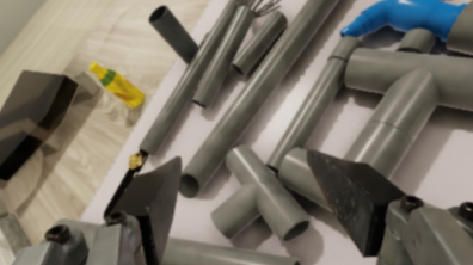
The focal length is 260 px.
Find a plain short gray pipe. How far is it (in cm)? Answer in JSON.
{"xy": [243, 65], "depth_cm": 28.6}
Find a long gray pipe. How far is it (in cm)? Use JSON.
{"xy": [303, 23], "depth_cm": 25.7}
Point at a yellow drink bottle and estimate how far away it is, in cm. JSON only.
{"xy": [128, 94], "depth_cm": 77.4}
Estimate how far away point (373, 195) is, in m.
0.08
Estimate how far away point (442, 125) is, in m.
0.18
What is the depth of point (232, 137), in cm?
24.8
